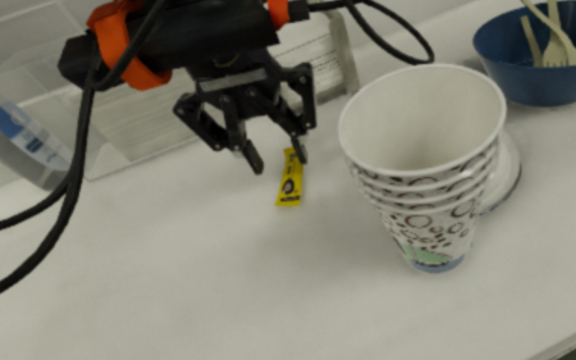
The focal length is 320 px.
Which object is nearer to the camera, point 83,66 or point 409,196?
point 409,196

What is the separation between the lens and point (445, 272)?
0.233 metres

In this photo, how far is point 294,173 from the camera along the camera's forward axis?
40.0 centimetres

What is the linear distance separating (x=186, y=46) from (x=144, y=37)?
2.7 cm

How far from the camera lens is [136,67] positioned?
0.222m

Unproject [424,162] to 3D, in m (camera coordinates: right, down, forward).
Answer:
(0.110, -0.013, 0.231)

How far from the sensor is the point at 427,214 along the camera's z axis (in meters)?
0.155

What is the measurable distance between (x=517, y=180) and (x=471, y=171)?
0.610ft

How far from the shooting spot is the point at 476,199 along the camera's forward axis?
0.527 ft

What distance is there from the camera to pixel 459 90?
0.177 metres

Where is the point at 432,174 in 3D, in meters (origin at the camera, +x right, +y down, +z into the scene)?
(0.070, -0.002, 0.138)

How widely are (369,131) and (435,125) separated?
1.90 inches

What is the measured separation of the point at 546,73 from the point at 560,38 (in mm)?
91

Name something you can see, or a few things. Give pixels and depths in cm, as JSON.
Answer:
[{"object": "yellow packet", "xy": [285, 199], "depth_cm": 37.6}]

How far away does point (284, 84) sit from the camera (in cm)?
49.1

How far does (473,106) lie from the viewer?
0.172 metres
